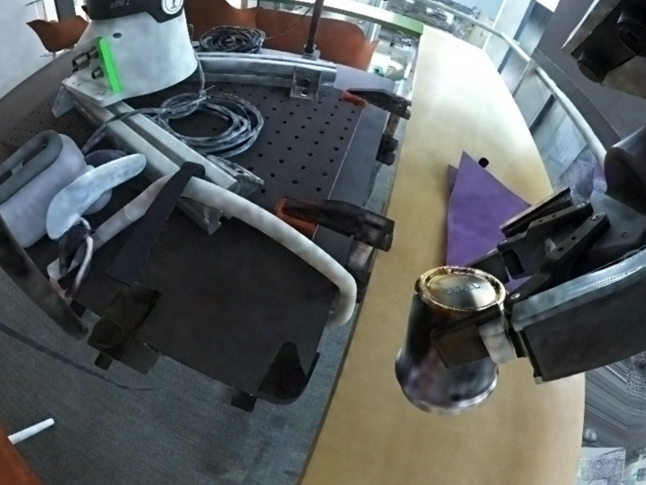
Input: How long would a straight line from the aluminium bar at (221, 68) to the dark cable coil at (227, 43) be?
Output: I get 243 millimetres.
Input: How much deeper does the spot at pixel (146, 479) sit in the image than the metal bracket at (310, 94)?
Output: I'd say 237 millimetres.
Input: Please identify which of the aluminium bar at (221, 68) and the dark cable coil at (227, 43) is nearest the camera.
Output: Closer: the aluminium bar
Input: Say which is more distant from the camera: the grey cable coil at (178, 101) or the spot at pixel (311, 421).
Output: The spot at pixel (311, 421) is deeper.
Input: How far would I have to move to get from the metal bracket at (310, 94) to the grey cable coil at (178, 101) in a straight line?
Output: That's roughly 191 millimetres.
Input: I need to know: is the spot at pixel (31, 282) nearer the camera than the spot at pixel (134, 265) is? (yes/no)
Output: yes
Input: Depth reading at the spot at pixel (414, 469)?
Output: 260 millimetres or so.
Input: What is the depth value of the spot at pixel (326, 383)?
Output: Roughly 977 millimetres from the viewpoint.
